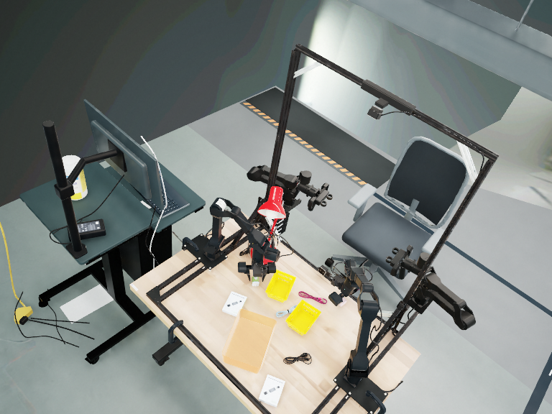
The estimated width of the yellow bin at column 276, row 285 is 0.11 m.
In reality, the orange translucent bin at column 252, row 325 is 0.19 m wide.
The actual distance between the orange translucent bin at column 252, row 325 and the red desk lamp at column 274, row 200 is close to 0.60 m.
